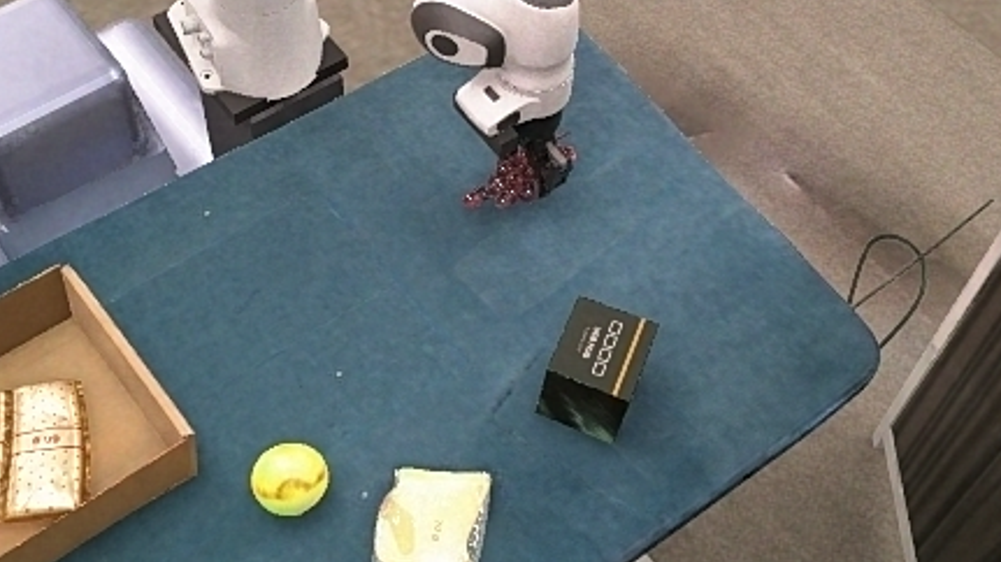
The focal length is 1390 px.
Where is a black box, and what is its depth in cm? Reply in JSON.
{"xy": [611, 347], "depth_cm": 149.8}
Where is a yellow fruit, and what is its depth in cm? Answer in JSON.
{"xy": [291, 474], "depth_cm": 142.5}
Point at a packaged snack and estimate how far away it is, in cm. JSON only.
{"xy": [45, 430], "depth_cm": 147.0}
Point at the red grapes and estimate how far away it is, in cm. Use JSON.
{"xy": [507, 175], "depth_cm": 169.2}
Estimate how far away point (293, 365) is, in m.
1.579
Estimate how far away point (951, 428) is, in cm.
207.2
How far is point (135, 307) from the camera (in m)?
1.603
